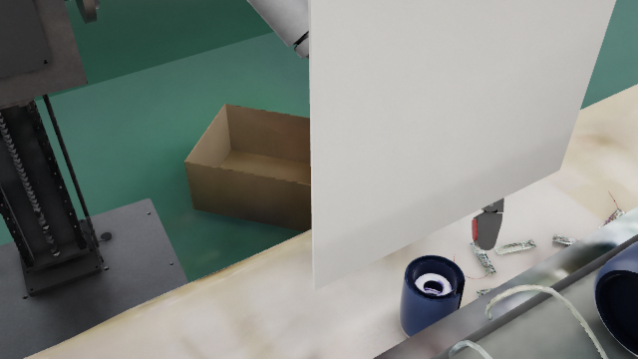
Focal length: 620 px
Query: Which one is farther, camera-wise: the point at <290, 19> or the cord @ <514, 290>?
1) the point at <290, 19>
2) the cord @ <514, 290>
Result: 1
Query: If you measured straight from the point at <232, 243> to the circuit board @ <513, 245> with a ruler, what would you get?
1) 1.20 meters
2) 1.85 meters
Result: 1
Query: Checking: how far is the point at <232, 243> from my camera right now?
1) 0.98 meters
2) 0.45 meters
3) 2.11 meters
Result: 3
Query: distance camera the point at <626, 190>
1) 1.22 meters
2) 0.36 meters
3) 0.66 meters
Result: 1
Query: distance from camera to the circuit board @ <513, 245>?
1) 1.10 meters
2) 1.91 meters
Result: 1
